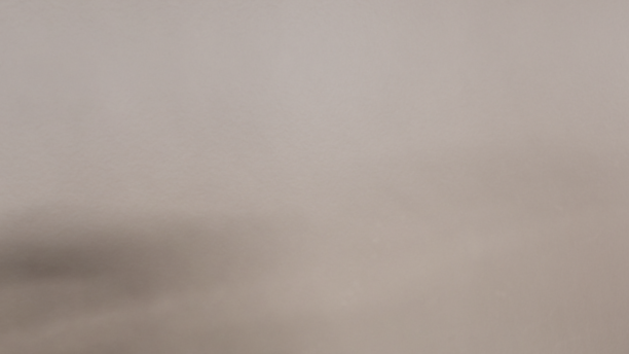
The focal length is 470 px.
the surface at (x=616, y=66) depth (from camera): 30.8cm
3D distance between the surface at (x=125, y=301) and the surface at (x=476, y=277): 19.6cm
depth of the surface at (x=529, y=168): 28.8cm
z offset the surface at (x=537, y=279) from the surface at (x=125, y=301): 9.4cm
